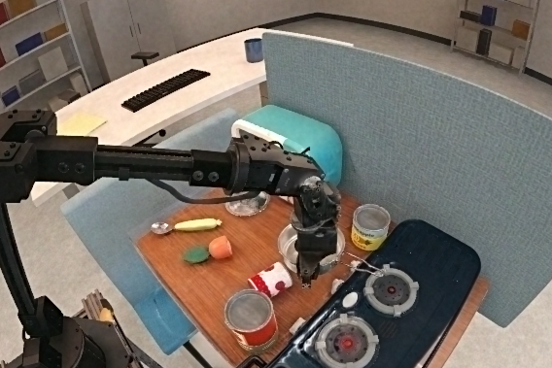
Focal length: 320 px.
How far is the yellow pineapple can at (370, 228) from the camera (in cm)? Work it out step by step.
Real size ~ 8.5 cm
Opposite edges: (368, 250), (373, 203)
Size in pixels = sqrt((373 - 368)**2 + (250 - 203)**2) = 47 px
Depth = focal length * real size / size in pixels = 320 * 8.5 / 47 = 57.9 cm
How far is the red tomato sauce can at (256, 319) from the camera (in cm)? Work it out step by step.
Real size ~ 6.6 cm
Opposite edges: (227, 326), (275, 316)
Size in pixels = sqrt((275 - 227)**2 + (326 - 316)**2) = 49 px
Depth = focal length * real size / size in pixels = 320 * 6.6 / 49 = 43.1 cm
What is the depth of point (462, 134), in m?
0.413
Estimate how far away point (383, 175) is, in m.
0.580
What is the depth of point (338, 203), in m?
0.336
